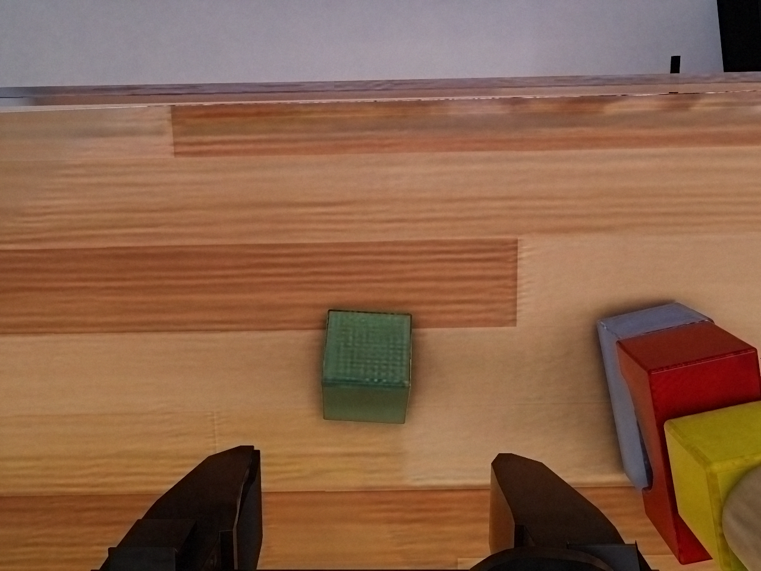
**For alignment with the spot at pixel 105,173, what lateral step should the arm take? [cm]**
Left 9.1 cm.

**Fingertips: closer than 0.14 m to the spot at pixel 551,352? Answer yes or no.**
Yes.

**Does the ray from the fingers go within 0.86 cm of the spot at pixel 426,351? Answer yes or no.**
No.

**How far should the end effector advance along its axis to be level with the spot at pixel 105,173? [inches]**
3.6 in.

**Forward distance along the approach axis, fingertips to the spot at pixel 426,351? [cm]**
9.1 cm.

